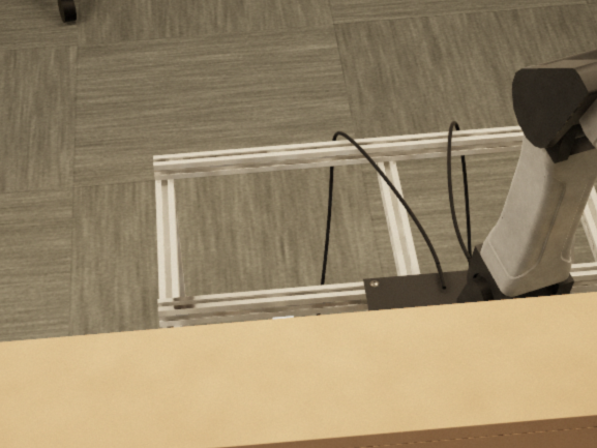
Give me the depth of the spot at (219, 284).
A: 5.51 m
B: 3.05 m
B: 3.05 m
Does the spot at (532, 375) or the spot at (348, 265) sit farther from the camera?
A: the spot at (348, 265)
B: the spot at (532, 375)
A: the spot at (348, 265)
which one is more distant the spot at (339, 169) or the spot at (509, 291)
A: the spot at (509, 291)
B: the spot at (339, 169)
B: the spot at (339, 169)
Estimate how far the spot at (392, 260) lies from the spot at (348, 265) in the physical scene.
A: 0.01 m
B: 0.07 m
C: 0.02 m
D: 0.04 m
B: 0.07 m
Please give distance of the spot at (532, 375) from the spot at (232, 168).
A: 0.60 m
B: 0.98 m
B: 0.98 m
If I'm looking through this camera, how far away is the spot at (392, 260)?
A: 3.08 m
B: 1.44 m
C: 2.11 m
D: 0.98 m
A: 3.08 m
Is the spot at (232, 168) out past 3 m from the camera?
A: No
B: Yes
A: No
Kindly provide the distance between the spot at (219, 284) and the spot at (509, 291).
A: 0.94 m
B: 2.28 m
C: 3.56 m
D: 1.46 m
D: 1.46 m
